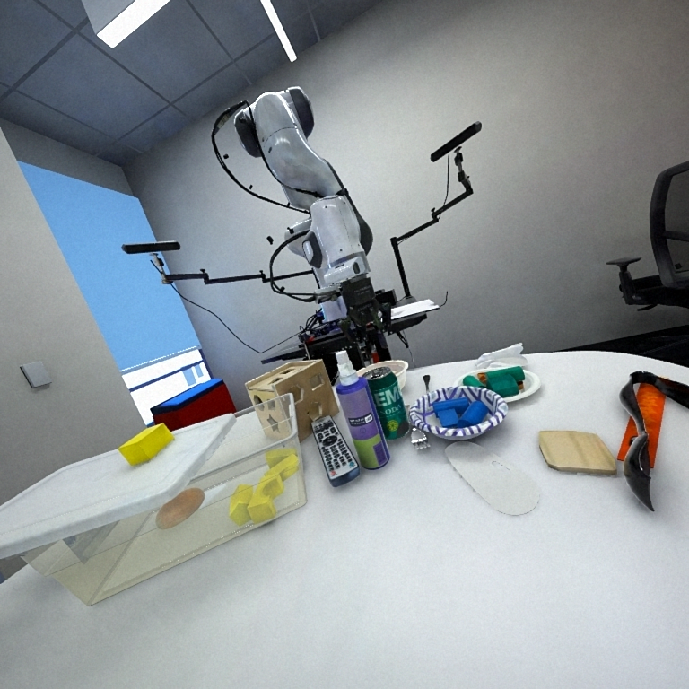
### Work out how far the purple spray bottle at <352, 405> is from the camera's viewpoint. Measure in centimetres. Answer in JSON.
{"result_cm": 36.5}

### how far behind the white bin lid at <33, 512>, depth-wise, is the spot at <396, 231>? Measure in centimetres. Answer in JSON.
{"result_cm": 173.3}

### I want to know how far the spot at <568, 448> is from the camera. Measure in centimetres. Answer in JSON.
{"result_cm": 30.9}

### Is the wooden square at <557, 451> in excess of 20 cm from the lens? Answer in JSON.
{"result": true}

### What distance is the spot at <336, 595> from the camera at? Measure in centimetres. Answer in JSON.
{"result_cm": 23.9}

